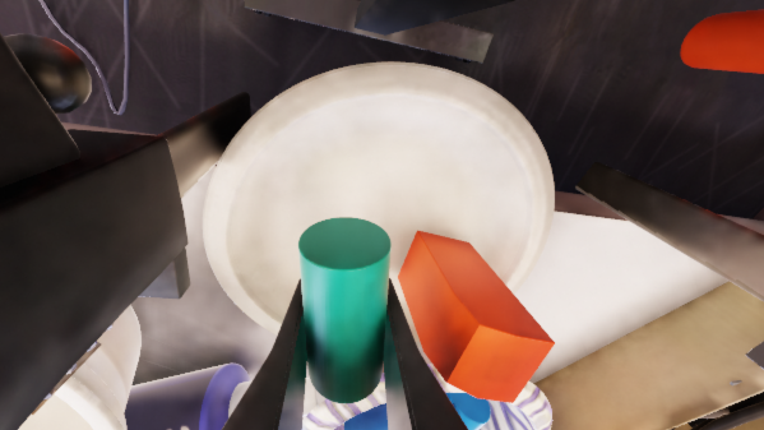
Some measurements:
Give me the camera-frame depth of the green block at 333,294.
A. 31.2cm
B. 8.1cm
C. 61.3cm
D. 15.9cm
B. 8.1cm
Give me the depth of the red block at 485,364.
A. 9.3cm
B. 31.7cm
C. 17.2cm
A. 9.3cm
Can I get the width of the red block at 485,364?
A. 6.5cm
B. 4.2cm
B. 4.2cm
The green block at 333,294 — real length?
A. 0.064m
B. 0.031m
A. 0.064m
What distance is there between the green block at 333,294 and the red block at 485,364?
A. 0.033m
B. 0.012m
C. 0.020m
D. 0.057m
D. 0.057m
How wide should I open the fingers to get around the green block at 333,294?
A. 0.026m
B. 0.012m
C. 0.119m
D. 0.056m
A. 0.026m
